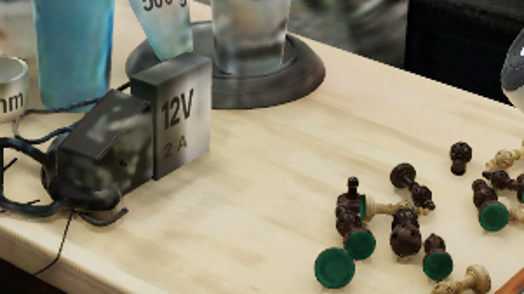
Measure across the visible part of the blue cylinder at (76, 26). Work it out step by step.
Actual span ≈ 8.9 cm
Opposite edges: (34, 29), (114, 24)
Apparent span = √((114 − 34)² + (29 − 24)²) = 80 px
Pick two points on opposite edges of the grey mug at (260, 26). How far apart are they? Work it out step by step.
Actual span ≈ 9.0 cm
Opposite edges: (212, 19), (287, 30)
Apparent span = √((287 − 212)² + (30 − 19)²) = 76 px
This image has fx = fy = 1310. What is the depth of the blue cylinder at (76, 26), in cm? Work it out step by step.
Depth = focal length × actual span / apparent span = 1310 × 8.9 / 80 = 145.7 cm
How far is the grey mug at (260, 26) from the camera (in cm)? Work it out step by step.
Depth = focal length × actual span / apparent span = 1310 × 9.0 / 76 = 155.1 cm
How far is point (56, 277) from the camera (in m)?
1.235
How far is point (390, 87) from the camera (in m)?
1.634
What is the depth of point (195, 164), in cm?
141.2
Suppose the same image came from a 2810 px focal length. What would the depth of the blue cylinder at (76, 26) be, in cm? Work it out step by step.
Depth = focal length × actual span / apparent span = 2810 × 8.9 / 80 = 312.6 cm
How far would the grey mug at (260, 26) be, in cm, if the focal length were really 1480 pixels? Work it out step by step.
Depth = focal length × actual span / apparent span = 1480 × 9.0 / 76 = 175.3 cm
